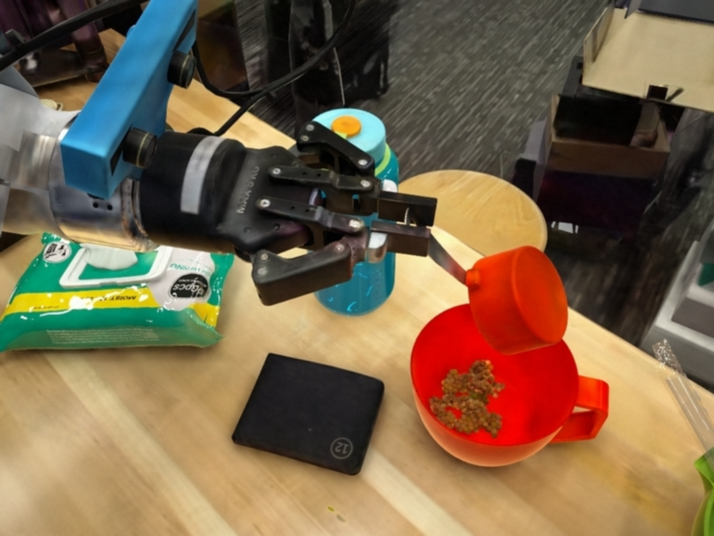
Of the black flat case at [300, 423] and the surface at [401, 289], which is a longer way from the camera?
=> The surface at [401, 289].
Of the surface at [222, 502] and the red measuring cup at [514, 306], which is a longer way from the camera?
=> The surface at [222, 502].
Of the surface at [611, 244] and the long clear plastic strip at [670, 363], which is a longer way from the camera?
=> The surface at [611, 244].
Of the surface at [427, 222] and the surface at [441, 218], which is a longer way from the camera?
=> The surface at [441, 218].
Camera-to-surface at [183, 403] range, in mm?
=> 577 millimeters.
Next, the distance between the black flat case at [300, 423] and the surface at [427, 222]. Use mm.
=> 251 millimeters.
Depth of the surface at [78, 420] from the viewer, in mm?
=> 567 millimeters.
